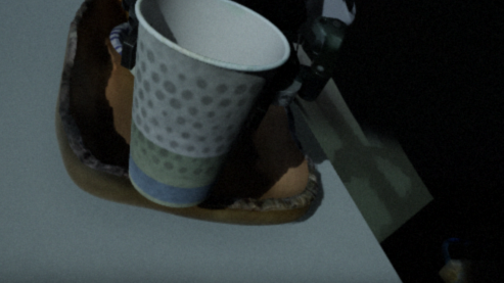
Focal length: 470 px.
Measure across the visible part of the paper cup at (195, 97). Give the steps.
Real size ≈ 7.2 cm
Edge pixels: (133, 95), (259, 100)
Size in the image = √((259 − 133)² + (100 − 95)²) = 126 px
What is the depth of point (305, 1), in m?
0.330
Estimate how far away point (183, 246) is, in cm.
40.2
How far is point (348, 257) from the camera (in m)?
0.479
